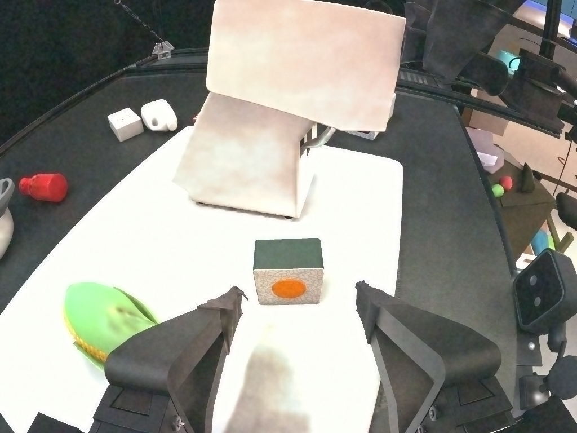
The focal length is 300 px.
Does the white toy jug at pixel (162, 116) fall at a range of less than 80 centimeters from the camera? Yes.
Could you check if the spot at (365, 273) is closer to the camera than 40 centimeters? Yes.
Measure the straight-line distance from the white toy jug at pixel (162, 116) to the red bottle at pixel (53, 193). Best guess: 16.6 centimeters.
camera to the red bottle at pixel (53, 193) distance pls Around 24.0 centimeters.
Tell me the distance between the camera and the spot at (121, 267). Roughly 18.9 centimeters from the viewpoint.
I need to know which of the spot at (71, 267) and the spot at (53, 81) is farther from the camera. The spot at (53, 81) sits farther back.
Need to know if the spot at (320, 417) is further from the camera than the spot at (512, 109). No.
